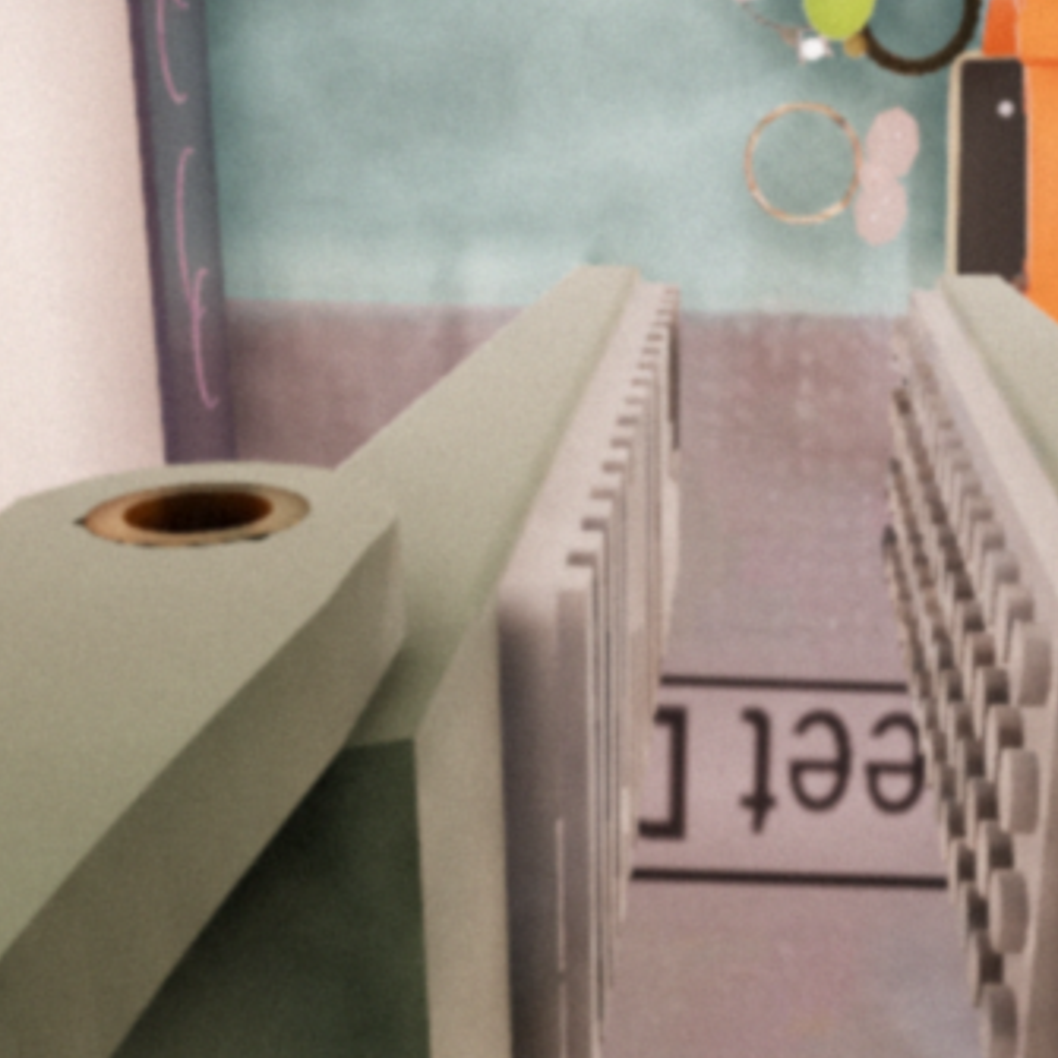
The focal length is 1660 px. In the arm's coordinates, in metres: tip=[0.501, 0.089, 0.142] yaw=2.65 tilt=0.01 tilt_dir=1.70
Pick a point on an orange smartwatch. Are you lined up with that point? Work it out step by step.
Orange smartwatch: pixel (1046, 99)
Where the gripper would land: (771, 194)
Error right in the picture ≈ 0.033 m
Error up in the picture ≈ 0.019 m
Picture right, in the arm's axes = (cos(yaw), sin(yaw)) = (cos(2.65), sin(2.65)) = (-0.882, 0.472)
Picture up, in the arm's axes = (-sin(yaw), cos(yaw)) = (-0.472, -0.882)
Move = error right × picture right + error up × picture up = 0.033 × (-0.882, 0.472) + 0.019 × (-0.472, -0.882) = (-0.038, -0.001) m
New position = tip + move = (0.501, 0.089) + (-0.038, -0.001) = (0.463, 0.088) m
Distance to move = √((-0.038)² + (-0.001)²) = 0.038 m
Lined up (within 0.02 m)? 0.038 ≥ 0.02, so no
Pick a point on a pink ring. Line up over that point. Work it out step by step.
Pink ring: pixel (876, 197)
Where the gripper would land: (771, 194)
Error right in the picture ≈ 0.017 m
Error up in the picture ≈ 0.001 m
Picture right, in the arm's axes = (cos(yaw), sin(yaw)) = (cos(2.65), sin(2.65)) = (-0.882, 0.472)
Picture up, in the arm's axes = (-sin(yaw), cos(yaw)) = (-0.472, -0.882)
Move = error right × picture right + error up × picture up = 0.017 × (-0.882, 0.472) + 0.001 × (-0.472, -0.882) = (-0.015, 0.007) m
New position = tip + move = (0.501, 0.089) + (-0.015, 0.007) = (0.486, 0.096) m
Distance to move = √((-0.015)² + 0.007²) = 0.017 m
Lined up before the move (within 0.02 m)? 0.017 < 0.02, so yes
